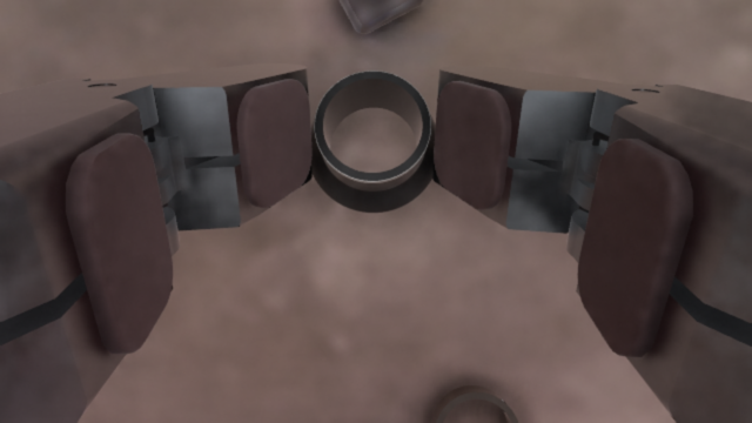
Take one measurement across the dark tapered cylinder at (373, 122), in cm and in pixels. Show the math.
Actual span: about 4.4 cm
Endpoints: (373, 70), (373, 212)
Span in the image = 212 - 70 = 142 px
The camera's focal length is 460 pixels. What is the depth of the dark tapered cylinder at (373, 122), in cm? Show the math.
Depth = focal length * actual span / span in the image = 460 * 4.4 / 142 = 14.3 cm
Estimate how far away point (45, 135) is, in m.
0.055
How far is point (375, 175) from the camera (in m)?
0.133
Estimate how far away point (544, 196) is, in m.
0.107
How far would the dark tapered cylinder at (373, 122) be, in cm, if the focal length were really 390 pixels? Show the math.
Depth = focal length * actual span / span in the image = 390 * 4.4 / 142 = 12.1 cm
